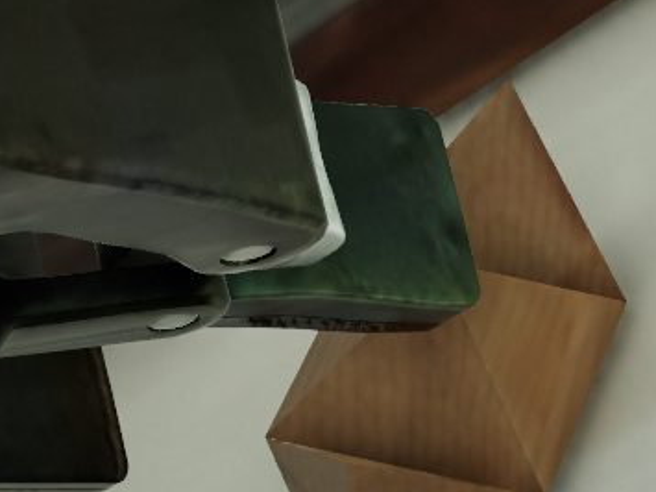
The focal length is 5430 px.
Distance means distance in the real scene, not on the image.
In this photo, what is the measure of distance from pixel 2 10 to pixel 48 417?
12.3 cm

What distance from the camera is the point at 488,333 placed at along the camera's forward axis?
0.577 meters

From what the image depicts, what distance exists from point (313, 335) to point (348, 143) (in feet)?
0.392

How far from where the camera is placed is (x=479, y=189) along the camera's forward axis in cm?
59.8

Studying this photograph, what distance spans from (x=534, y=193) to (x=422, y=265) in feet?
0.182

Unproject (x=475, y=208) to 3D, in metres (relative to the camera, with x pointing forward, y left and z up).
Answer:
(0.598, -0.016, 0.004)

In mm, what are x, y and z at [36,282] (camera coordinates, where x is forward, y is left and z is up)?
(505, 27, -3)

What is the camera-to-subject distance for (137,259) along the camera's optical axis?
0.513m

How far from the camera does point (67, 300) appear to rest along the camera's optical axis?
0.506m

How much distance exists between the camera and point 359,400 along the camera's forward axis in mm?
578

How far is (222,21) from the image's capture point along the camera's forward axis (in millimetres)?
493

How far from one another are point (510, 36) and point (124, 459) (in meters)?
0.106

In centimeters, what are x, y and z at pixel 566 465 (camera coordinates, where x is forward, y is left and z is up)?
(57.7, -2.5, -2.3)

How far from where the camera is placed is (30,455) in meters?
0.576

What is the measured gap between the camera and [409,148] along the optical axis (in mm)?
548

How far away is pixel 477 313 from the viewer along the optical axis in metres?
0.577
